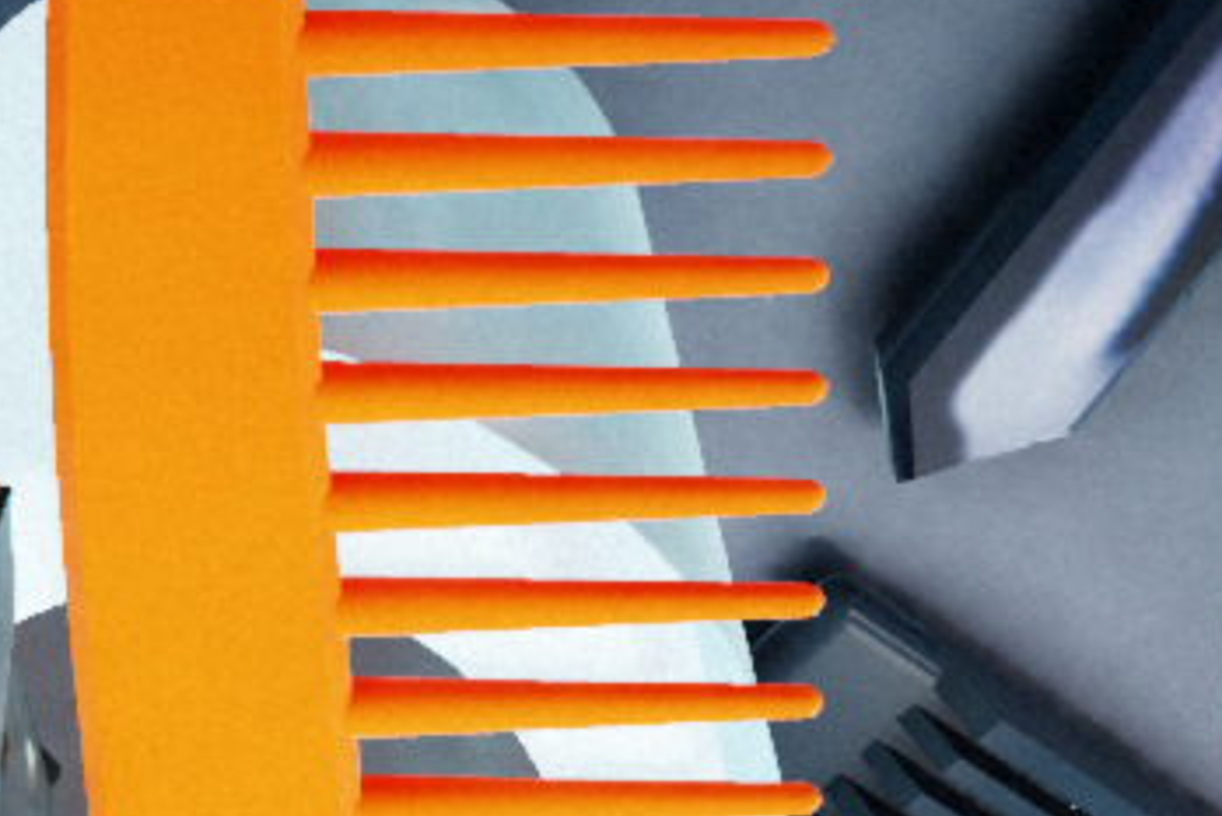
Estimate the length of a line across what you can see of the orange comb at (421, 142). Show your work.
Real size: about 4.0 cm
Edges: (45, 136), (826, 149)
Apparent size = sqrt((826 - 45)^2 + (149 - 136)^2) = 781 px
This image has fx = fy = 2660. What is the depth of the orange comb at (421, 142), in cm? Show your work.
Distance = focal length * real size / apparent size = 2660 * 4.0 / 781 = 13.6 cm
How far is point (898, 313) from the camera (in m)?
0.23
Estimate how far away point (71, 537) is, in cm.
14.5
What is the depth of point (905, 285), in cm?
23.8
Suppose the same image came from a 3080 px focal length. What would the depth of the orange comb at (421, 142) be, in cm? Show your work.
Distance = focal length * real size / apparent size = 3080 * 4.0 / 781 = 15.8 cm
